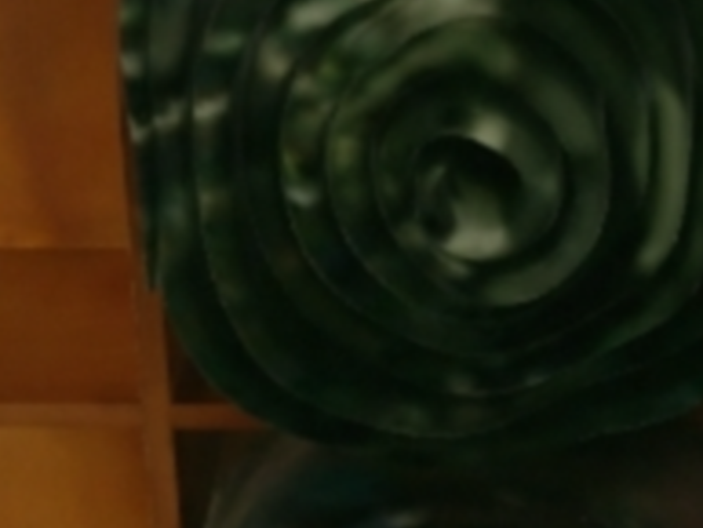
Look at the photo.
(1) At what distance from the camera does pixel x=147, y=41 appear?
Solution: 226 mm
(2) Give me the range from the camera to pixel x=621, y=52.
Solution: 230 mm
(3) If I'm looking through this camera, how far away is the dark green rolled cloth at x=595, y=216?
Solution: 226 mm
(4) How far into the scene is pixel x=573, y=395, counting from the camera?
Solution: 253 mm
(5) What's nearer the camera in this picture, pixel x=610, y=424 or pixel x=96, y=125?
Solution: pixel x=610, y=424
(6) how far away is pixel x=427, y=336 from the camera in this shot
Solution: 240 mm
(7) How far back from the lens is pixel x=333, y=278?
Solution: 235 mm
